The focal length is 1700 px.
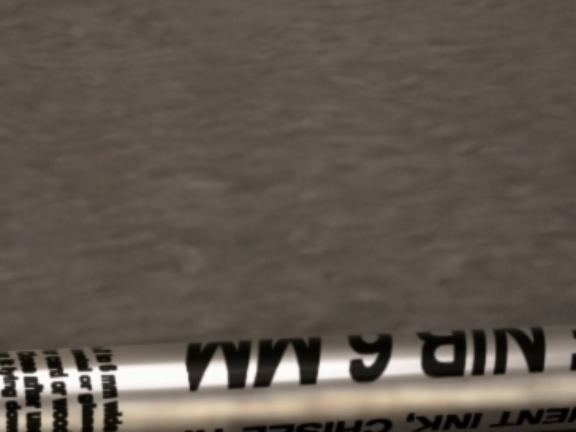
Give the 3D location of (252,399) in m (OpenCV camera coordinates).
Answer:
(-0.004, 0.021, 0.190)

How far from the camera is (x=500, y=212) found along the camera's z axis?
0.267m

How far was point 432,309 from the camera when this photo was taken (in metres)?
0.236

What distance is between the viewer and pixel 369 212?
0.260m

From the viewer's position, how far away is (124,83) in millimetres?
290

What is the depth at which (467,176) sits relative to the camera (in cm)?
27.7

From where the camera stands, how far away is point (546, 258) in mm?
255

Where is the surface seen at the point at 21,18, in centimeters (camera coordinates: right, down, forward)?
(-4.9, -3.6, 31.0)

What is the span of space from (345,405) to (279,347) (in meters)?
0.010

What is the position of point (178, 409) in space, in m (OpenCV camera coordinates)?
(-0.012, 0.021, 0.187)

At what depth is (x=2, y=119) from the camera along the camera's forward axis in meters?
0.270

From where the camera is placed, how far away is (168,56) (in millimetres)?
306

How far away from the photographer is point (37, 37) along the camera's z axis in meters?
0.304

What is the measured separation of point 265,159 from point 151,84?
31 millimetres
